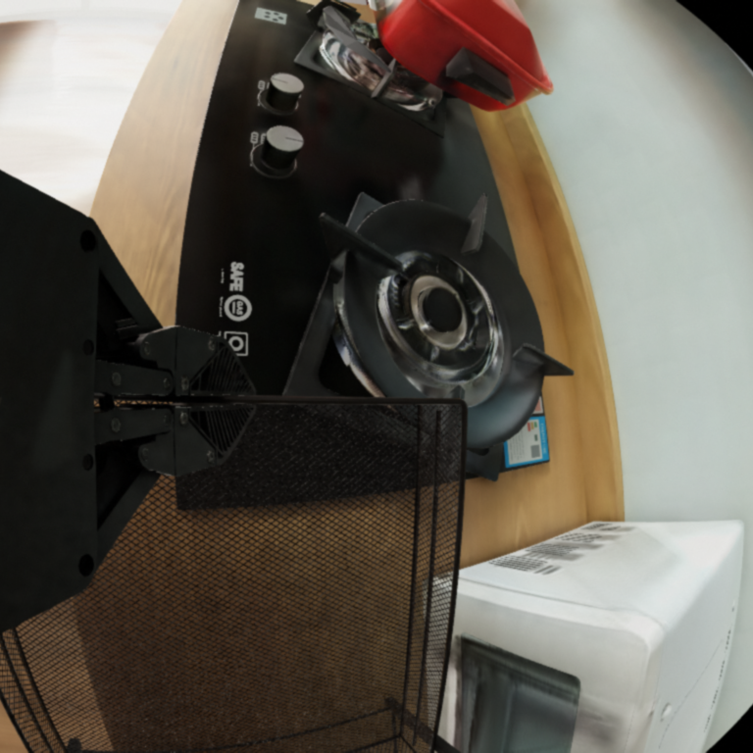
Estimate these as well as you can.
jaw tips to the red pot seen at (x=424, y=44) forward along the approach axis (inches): 5.0
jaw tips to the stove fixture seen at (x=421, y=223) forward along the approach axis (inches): 6.7
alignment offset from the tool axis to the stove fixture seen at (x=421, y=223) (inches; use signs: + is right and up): 4.0, 6.6
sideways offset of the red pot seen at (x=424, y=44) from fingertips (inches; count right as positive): 4.6
